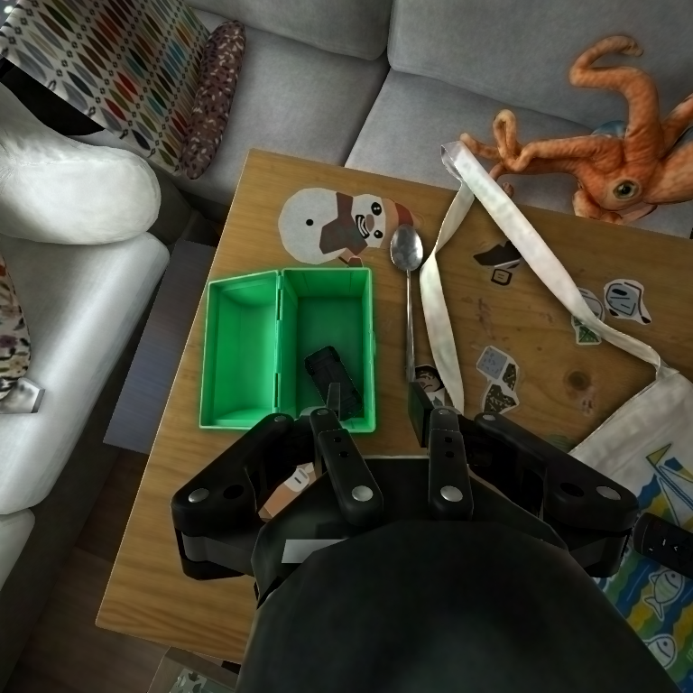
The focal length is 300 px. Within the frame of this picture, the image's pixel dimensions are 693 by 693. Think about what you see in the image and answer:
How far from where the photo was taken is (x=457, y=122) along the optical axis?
0.955m

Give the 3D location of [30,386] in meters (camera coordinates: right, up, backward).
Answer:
(-0.839, -0.107, -0.802)

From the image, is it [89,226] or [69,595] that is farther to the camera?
[69,595]

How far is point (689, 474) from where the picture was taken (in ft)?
0.938

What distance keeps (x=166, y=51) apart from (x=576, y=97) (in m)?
1.166

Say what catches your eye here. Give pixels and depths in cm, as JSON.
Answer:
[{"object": "dark remote", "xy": [677, 558], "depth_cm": 25.8}, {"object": "silver spoon", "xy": [401, 256], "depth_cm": 32.4}, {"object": "orange plush octopus", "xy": [619, 154], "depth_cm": 75.1}, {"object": "speckled bolster cushion", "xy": [227, 63], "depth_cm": 92.7}]

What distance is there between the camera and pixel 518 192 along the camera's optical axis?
910 mm

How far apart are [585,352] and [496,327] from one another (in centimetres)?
9.3

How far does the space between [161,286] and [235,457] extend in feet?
3.053

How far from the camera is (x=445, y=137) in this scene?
0.946 meters

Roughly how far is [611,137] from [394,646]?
109.6 cm

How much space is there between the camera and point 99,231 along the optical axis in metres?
0.827

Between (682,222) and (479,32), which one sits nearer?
(479,32)

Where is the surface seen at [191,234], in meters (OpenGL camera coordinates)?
(-0.557, 0.404, -1.087)

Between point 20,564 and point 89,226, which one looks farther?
point 20,564

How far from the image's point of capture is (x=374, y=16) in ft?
2.859

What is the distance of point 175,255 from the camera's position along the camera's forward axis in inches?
34.81

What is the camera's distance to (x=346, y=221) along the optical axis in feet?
1.093
